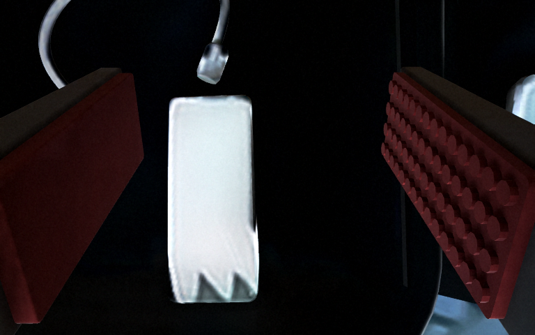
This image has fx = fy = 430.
Report the horizontal and vertical correction that brings the gripper in line with the white adapter at (210,219). Use a full sentence. In the plane perpendicular to the gripper's axis, the tool must move to align with the white adapter at (210,219) by 1.9 cm left and 4.8 cm down.
Report the horizontal and vertical correction that brings the gripper in line with the spot at (97,2). Use a full sentence. In the plane perpendicular to the gripper's axis, the tool must move to align with the spot at (97,2) by 7.0 cm left and 1.9 cm up.
from the fingertips, is the spot at (262,157) under 10 cm away Yes
Exercise: find the lateral displacement from the fingertips to the spot at (90,67). Use a full sentence. Laterally, the spot at (90,67) lies away from the gripper tips by 7.3 cm left.
how far is the white adapter at (210,219) in front of gripper along the direction its pointing
Use a full sentence. To be level with the white adapter at (210,219), the gripper must still advance 2.8 cm.
